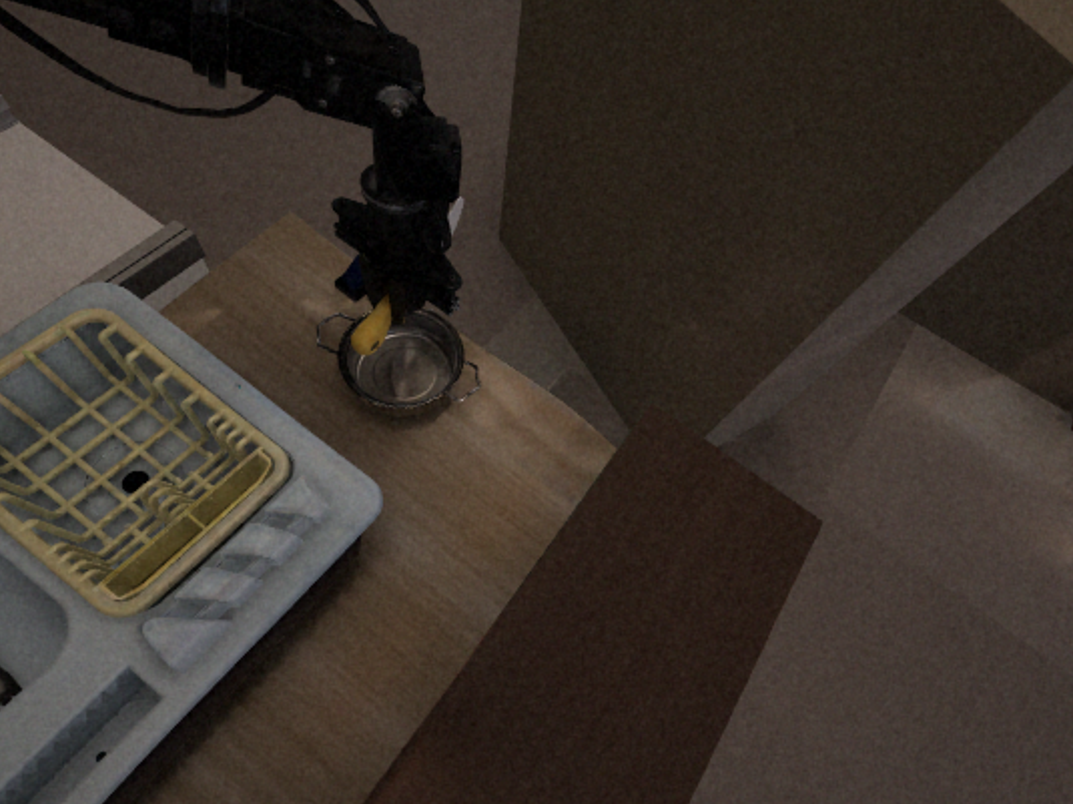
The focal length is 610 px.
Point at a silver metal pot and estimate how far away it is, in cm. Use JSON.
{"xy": [394, 383], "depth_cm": 53.1}
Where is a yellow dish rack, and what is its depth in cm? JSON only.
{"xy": [199, 542], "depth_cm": 36.8}
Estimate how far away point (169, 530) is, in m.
0.37
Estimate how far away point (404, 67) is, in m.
0.29
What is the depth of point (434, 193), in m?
0.35
